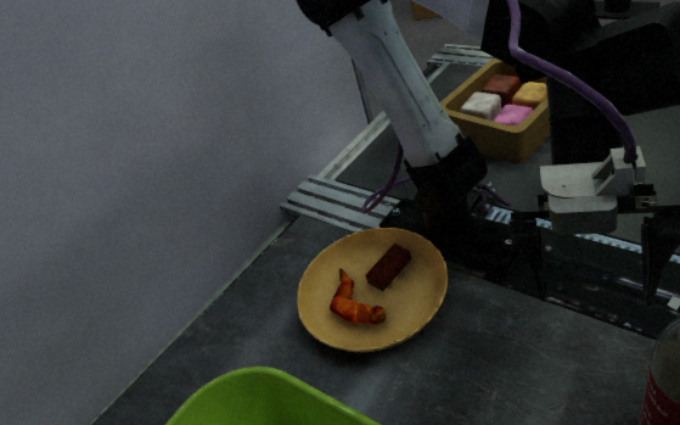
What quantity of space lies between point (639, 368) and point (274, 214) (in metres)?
0.578

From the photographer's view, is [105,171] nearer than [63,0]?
No

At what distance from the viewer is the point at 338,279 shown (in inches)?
28.46

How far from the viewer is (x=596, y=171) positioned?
13.24 inches

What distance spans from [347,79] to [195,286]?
1.492ft

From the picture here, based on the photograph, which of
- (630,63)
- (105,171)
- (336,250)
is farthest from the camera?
(336,250)

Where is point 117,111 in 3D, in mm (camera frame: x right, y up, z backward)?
(-264, 121, -628)

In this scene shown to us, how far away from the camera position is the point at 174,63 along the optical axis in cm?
67.0

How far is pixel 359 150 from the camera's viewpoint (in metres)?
0.950

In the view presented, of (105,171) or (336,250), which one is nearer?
(105,171)

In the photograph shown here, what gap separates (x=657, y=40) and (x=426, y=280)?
0.412 m

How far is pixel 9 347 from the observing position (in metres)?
0.603

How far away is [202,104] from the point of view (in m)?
0.719

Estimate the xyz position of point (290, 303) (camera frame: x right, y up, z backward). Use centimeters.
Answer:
(-6.7, -12.5, -72.2)

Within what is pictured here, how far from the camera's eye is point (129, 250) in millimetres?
688

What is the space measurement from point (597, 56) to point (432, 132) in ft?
0.767

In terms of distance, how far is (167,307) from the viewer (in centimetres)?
75.8
